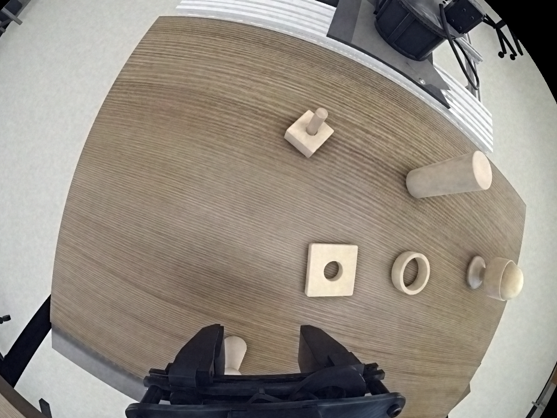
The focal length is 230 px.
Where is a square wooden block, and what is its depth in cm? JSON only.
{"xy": [345, 266], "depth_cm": 18.9}
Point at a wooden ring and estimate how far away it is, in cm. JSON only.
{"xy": [397, 274], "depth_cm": 18.8}
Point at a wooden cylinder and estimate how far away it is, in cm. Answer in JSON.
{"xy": [452, 180], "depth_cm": 12.8}
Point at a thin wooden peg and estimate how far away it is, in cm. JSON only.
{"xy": [321, 115], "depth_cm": 14.0}
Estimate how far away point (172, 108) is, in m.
0.19
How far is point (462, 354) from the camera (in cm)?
20.9
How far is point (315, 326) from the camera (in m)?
0.21
